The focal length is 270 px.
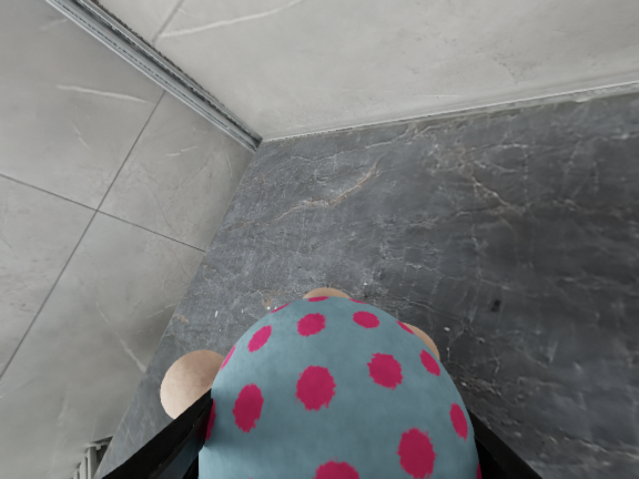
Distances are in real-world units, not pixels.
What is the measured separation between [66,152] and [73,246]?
16.1 cm

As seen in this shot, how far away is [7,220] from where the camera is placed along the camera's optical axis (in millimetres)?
439

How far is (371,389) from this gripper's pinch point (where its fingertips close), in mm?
35

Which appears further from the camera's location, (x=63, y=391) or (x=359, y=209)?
(x=63, y=391)

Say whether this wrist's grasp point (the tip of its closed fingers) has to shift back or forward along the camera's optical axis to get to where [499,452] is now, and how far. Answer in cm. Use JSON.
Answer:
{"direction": "back", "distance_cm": 2.7}

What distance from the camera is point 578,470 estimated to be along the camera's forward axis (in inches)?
5.38

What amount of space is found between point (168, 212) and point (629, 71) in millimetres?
674

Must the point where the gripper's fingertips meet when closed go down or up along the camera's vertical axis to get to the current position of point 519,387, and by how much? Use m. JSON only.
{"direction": "down", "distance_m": 0.035}

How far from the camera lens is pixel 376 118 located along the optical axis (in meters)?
0.38

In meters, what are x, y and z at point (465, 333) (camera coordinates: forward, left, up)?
(0.195, -0.108, -0.069)

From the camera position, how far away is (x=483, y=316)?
191mm

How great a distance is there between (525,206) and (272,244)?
30.9cm

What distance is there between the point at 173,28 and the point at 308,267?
0.41 m

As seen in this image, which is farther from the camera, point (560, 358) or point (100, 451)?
point (100, 451)

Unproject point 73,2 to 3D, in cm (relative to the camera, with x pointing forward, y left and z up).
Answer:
(41.3, 36.3, 35.2)

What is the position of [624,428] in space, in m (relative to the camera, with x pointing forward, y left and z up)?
(0.132, -0.156, -0.096)

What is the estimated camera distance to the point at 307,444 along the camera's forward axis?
60 mm

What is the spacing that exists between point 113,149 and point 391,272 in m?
0.54

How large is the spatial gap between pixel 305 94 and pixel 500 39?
266mm

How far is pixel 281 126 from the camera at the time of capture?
548mm

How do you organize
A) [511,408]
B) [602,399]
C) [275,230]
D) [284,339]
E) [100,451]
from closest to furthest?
[284,339]
[602,399]
[511,408]
[275,230]
[100,451]

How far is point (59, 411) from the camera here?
1.740 ft

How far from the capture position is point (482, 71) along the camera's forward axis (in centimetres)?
25.5

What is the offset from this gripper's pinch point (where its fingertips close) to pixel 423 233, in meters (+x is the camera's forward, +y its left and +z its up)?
(0.157, -0.093, 0.063)

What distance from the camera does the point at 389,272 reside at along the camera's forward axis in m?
0.26

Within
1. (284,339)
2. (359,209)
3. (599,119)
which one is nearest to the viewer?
(284,339)

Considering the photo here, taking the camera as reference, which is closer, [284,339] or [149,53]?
[284,339]
